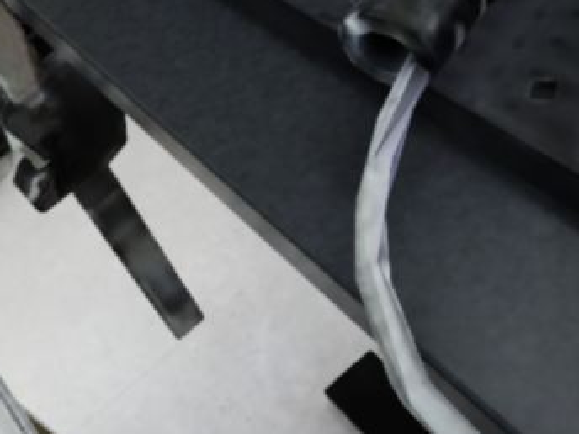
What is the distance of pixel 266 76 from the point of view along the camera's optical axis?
209mm

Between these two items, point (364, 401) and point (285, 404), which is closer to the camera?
point (364, 401)

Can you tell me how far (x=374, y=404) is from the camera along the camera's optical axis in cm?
87.5

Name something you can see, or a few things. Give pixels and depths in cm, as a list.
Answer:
- black cylinder (404, 17): 14.1 cm

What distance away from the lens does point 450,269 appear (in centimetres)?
16.5

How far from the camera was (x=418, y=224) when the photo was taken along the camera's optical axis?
0.567 ft

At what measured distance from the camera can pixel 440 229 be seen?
0.171 m

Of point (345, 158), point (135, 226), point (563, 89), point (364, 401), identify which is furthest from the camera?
point (364, 401)

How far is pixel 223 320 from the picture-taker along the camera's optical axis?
102.5cm

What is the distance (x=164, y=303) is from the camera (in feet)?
1.297

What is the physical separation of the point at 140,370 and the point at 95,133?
0.743 meters

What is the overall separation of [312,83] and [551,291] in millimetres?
76

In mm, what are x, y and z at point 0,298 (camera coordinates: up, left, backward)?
(-111, 392, -1141)

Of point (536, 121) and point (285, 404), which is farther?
point (285, 404)

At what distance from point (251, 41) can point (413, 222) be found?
0.072m

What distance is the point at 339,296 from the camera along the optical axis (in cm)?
17.9

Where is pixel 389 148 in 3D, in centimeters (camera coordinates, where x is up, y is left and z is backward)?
(1.1, -1.6, -14.1)

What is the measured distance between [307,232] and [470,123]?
0.127 ft
